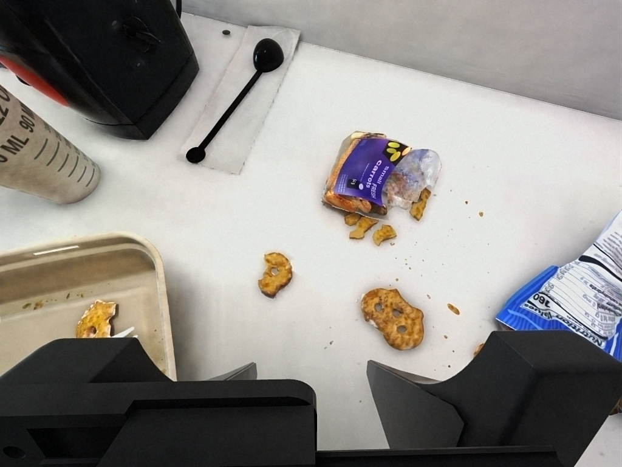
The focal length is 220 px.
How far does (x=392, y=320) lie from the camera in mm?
204

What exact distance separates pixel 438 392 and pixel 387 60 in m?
0.38

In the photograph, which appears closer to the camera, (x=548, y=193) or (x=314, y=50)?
(x=548, y=193)

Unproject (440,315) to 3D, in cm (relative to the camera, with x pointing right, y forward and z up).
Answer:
(12.2, 21.1, -7.7)

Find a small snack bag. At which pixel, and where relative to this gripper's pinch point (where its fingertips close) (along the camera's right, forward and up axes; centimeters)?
[371,175], offset (5.5, 6.1, 14.1)

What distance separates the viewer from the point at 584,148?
0.879 feet

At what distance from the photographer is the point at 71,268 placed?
0.597ft

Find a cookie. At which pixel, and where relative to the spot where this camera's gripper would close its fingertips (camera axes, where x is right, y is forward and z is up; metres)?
(397, 340), offset (0.076, 0.053, -0.008)

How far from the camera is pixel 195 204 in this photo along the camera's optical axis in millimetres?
249

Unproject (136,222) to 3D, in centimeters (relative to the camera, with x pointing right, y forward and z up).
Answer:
(-18.8, 24.3, 1.1)

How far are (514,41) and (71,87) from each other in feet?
1.49

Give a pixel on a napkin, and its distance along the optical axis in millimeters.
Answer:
(230, 138), 274 millimeters

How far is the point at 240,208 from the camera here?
9.72 inches

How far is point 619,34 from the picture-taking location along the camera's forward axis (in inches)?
8.62

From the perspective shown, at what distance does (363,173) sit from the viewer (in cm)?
21.0

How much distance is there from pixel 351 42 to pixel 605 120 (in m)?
0.34

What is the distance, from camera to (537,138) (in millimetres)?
273

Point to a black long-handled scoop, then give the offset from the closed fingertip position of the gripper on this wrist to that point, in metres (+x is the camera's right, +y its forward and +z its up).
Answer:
(264, 58), offset (-0.062, 0.148, 0.317)

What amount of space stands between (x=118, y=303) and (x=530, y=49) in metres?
0.50

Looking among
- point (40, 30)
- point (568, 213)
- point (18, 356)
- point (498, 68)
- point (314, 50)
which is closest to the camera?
point (40, 30)
